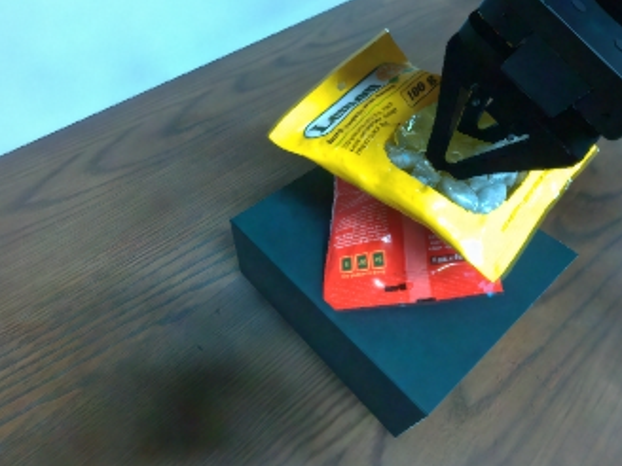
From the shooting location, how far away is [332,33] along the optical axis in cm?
68.9

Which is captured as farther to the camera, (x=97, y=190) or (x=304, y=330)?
(x=97, y=190)

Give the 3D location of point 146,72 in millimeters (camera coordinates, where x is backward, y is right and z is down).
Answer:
(-615, -270, -253)

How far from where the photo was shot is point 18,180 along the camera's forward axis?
431 mm

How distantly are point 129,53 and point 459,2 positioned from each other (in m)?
0.612

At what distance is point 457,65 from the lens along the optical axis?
0.160 m

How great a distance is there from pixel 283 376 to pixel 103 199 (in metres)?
0.296

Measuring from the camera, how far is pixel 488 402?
29.4cm

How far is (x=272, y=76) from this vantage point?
1.952 feet

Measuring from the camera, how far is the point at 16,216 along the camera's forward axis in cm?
39.5

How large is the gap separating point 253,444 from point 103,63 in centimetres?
57.2

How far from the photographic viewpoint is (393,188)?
21.1cm

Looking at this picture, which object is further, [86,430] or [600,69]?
[86,430]

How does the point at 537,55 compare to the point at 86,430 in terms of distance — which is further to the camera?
the point at 86,430

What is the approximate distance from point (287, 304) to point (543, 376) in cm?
22.7

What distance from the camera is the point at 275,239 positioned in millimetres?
286

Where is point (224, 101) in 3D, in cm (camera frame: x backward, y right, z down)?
(-55.0, -12.8, -18.4)
